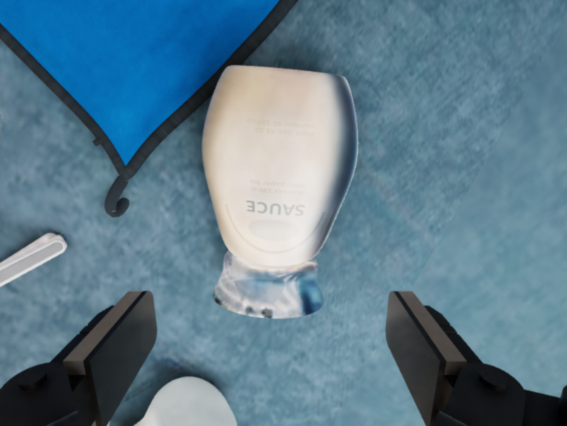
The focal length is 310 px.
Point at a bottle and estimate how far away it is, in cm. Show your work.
Location: (290, 198)
Opposite edges: (265, 317), (286, 68)
Apparent size = sqrt((286 - 265)^2 + (317 - 68)^2) = 250 px
Actual size ≈ 14.8 cm
Depth = focal length * actual size / apparent size = 310 * 14.8 / 250 = 18.4 cm
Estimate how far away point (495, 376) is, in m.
0.068
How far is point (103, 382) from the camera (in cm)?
8.2
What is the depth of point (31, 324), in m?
0.265
